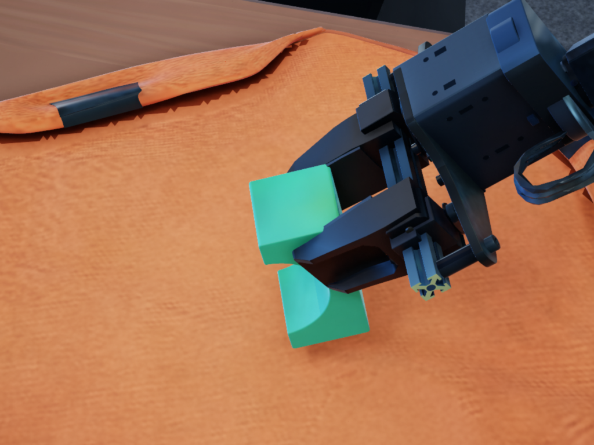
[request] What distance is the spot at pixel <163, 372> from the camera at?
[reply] 63.0 centimetres
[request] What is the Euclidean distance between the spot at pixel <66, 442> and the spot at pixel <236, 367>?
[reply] 6.9 centimetres
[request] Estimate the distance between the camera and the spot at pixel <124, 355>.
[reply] 63.6 centimetres
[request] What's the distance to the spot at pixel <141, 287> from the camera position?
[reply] 65.8 centimetres
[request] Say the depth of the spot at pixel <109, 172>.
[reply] 69.8 centimetres
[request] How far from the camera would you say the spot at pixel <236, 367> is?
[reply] 63.0 centimetres
